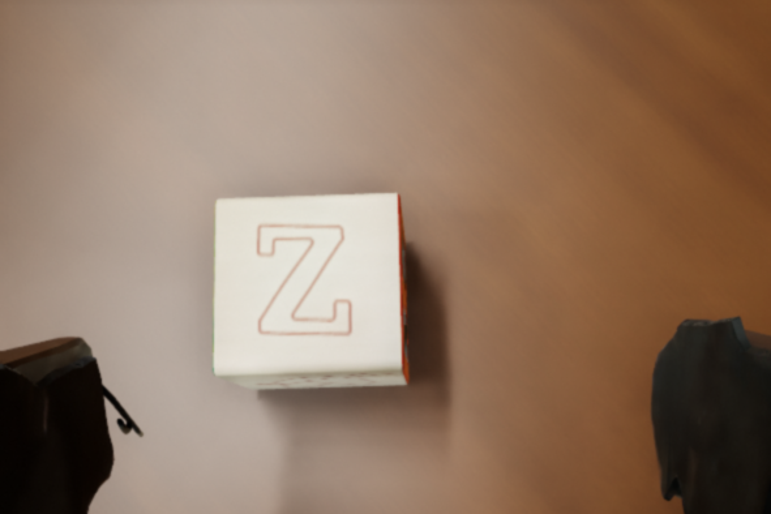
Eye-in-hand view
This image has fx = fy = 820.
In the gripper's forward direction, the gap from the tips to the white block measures 32mm.
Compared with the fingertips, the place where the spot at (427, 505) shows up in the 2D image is lower.
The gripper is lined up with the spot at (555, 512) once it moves 30mm to the right and 52mm down.
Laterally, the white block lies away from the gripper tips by 14mm to the left.
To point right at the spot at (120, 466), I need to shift 53mm to the left and 46mm down.
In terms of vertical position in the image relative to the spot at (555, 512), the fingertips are further up.
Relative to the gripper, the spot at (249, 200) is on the left.
